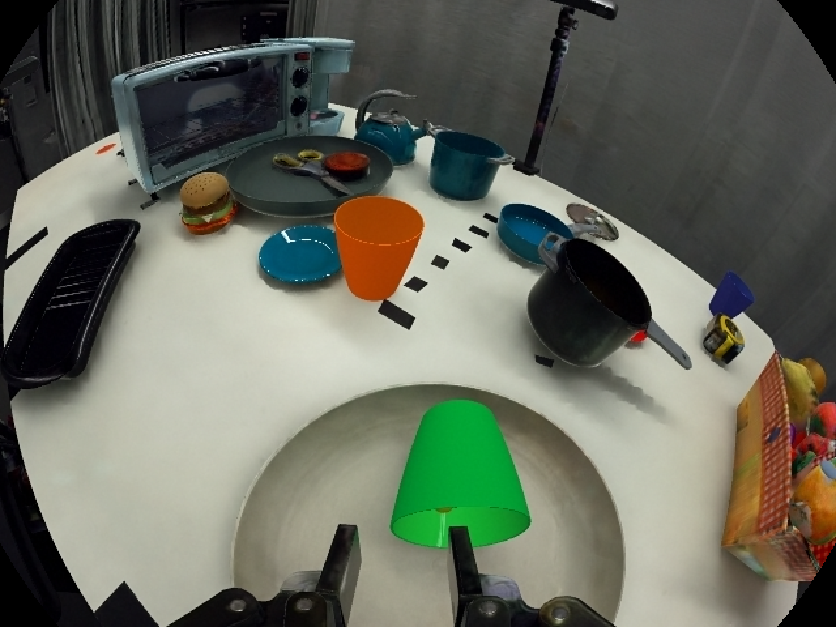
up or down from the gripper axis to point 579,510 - down
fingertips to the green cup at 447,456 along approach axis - 0.054 metres
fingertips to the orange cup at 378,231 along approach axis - 0.222 metres
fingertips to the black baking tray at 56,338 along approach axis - 0.096 metres
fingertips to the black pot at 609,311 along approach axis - 0.129 metres
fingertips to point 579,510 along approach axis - 0.088 metres
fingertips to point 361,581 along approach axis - 0.045 metres
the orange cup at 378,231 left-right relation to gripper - left
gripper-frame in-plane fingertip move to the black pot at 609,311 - right 0.158 metres / up 0.085 metres
